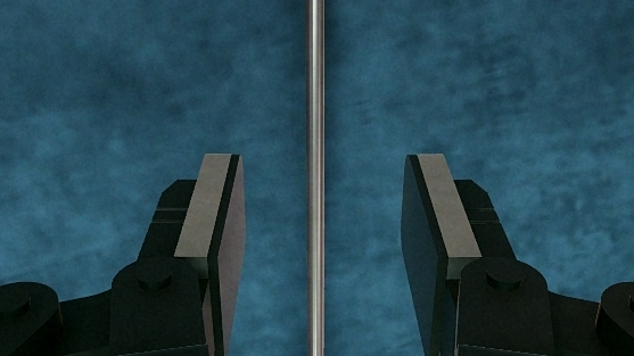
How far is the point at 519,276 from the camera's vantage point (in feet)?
0.35

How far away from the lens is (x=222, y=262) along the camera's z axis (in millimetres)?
122

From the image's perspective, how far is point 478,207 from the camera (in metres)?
0.14

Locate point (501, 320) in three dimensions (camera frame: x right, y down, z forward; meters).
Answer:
(0.024, 0.019, 0.102)

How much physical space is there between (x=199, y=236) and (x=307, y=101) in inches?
2.62

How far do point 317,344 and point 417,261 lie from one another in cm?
8.2

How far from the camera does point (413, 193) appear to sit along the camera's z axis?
14.0cm

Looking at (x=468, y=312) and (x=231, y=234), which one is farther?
(x=231, y=234)

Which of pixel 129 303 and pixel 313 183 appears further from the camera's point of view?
pixel 313 183

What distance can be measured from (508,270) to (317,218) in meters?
0.09

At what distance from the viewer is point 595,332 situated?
108mm

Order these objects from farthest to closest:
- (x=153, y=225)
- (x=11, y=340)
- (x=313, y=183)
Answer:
1. (x=313, y=183)
2. (x=153, y=225)
3. (x=11, y=340)

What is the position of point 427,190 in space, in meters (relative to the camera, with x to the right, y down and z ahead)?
(0.019, 0.002, 0.134)

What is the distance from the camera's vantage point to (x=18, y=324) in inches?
3.98

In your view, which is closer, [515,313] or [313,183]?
[515,313]

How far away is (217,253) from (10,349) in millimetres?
33

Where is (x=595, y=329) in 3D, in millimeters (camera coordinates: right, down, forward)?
(38, 21, 108)

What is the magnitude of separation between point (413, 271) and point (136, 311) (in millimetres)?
56

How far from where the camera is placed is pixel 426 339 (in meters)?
0.13

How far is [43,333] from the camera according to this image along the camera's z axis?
10.2 centimetres

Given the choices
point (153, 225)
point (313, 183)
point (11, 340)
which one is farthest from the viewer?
point (313, 183)

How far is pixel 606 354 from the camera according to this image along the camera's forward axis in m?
0.10

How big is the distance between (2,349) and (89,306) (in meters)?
0.02
